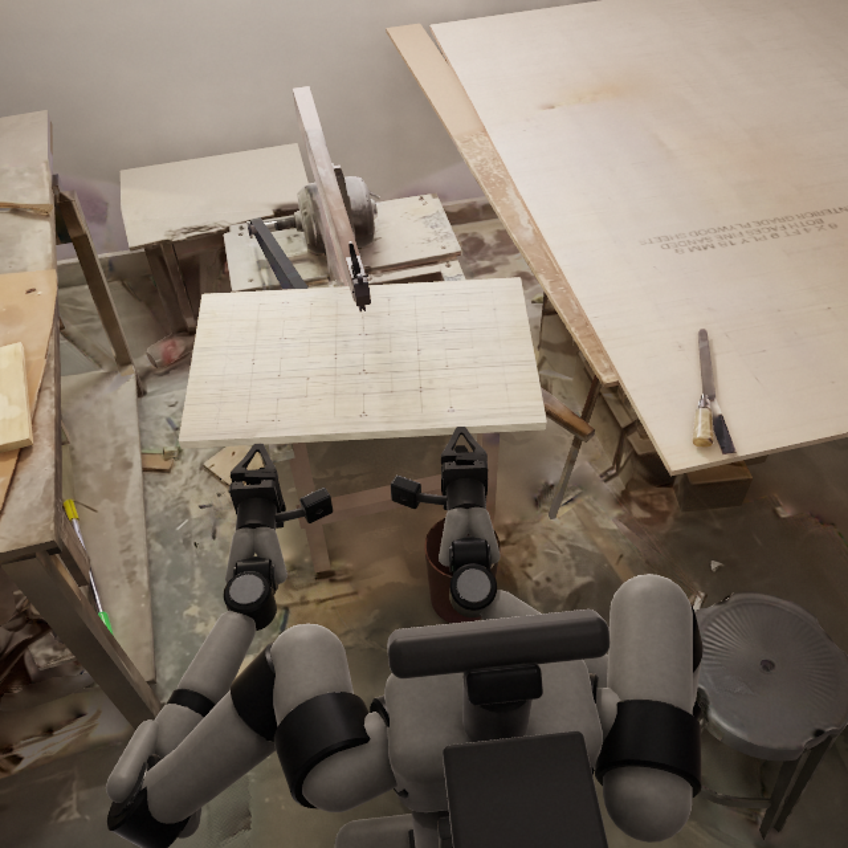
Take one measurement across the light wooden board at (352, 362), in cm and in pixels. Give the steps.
Physical size: about 57.0 cm
Edges: (189, 371), (533, 353)
Size in the image = sqrt((533 - 189)^2 + (371 - 353)^2) = 344 px
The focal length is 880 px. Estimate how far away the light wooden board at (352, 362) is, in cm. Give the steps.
Depth = focal length * physical size / size in the image = 880 * 57.0 / 344 = 145.8 cm
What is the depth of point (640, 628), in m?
0.868
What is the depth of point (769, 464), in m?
2.374
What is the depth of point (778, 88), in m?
2.210
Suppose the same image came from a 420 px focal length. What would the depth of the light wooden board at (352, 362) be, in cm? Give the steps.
Depth = focal length * physical size / size in the image = 420 * 57.0 / 344 = 69.6 cm
